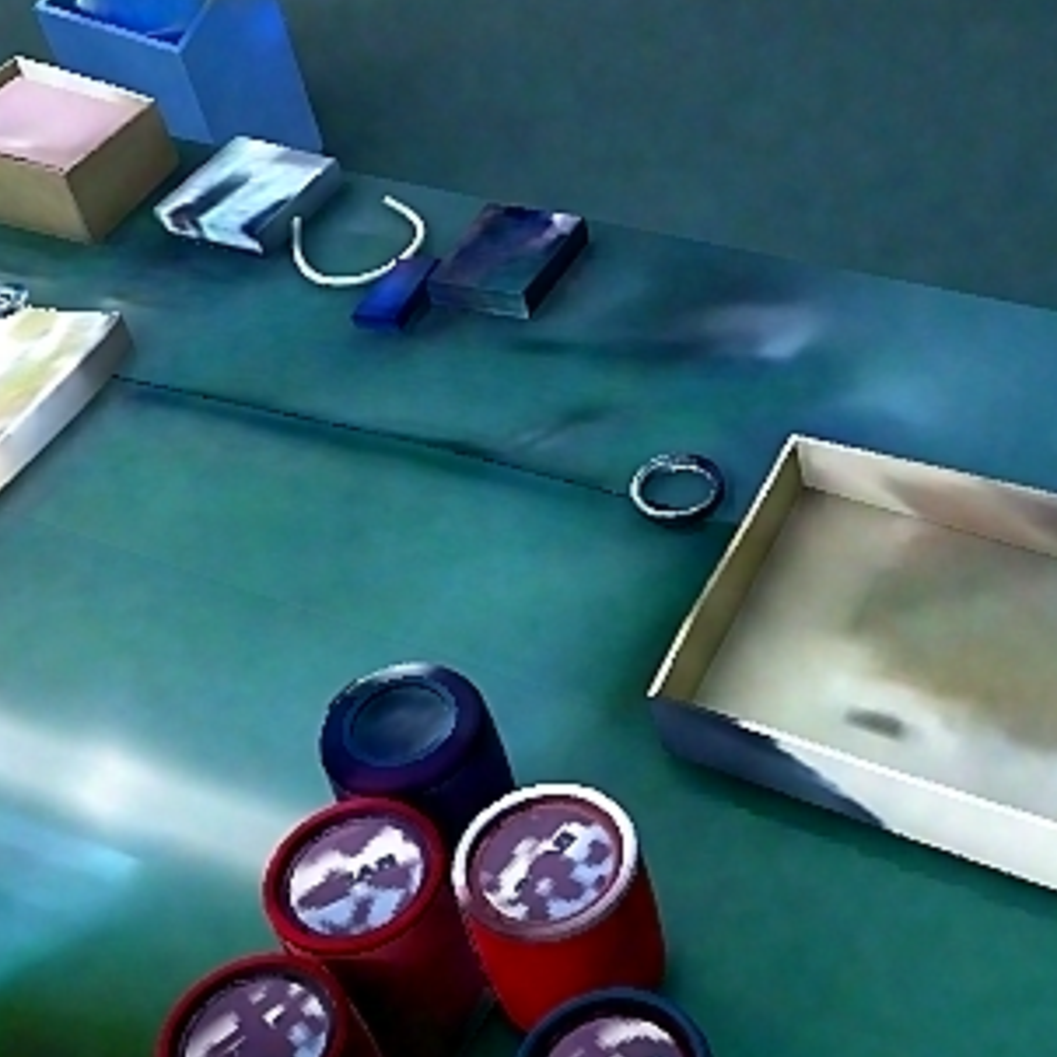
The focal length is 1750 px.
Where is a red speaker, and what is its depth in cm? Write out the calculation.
Position in the image: (533, 876)
Opposite edges: (466, 929), (647, 873)
Apparent span = √((647 − 466)² + (929 − 873)²) = 189 px
Real span ≈ 7.4 cm
Depth = focal length × real span ÷ apparent span = 1750 × 7.4 ÷ 189 = 68.5 cm
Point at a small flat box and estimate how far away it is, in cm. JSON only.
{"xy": [533, 243], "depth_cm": 109.6}
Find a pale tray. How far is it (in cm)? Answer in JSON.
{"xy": [943, 687], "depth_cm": 83.9}
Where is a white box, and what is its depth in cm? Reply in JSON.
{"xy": [236, 204], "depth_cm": 116.5}
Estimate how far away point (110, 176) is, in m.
1.193
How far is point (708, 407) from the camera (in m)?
1.002
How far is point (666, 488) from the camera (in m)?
0.961
